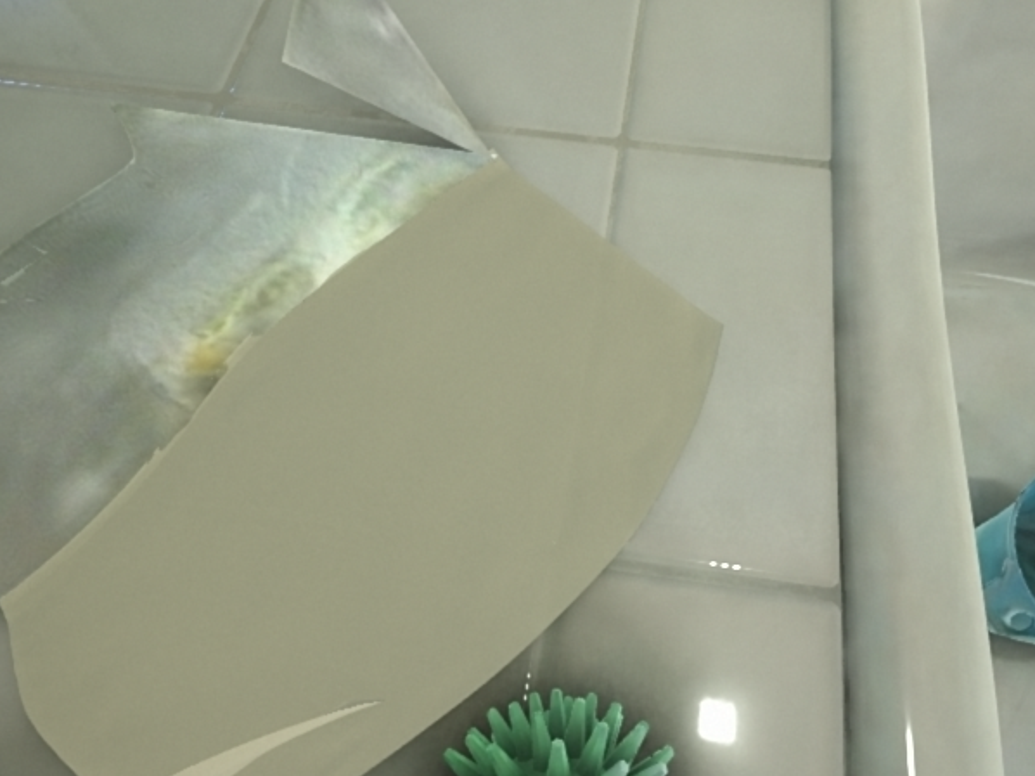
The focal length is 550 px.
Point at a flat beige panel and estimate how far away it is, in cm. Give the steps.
Pixel: (267, 530)
Opposite edges: (14, 661), (520, 175)
Size in pixels = √((520 - 14)² + (661 - 175)²) = 702 px
True size ≈ 14.8 cm
Distance from the camera = focal length · true size / size in pixels = 550 · 14.8 / 702 = 11.6 cm
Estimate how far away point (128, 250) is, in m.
0.115
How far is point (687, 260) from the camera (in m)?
0.135
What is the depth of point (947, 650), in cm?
10.2
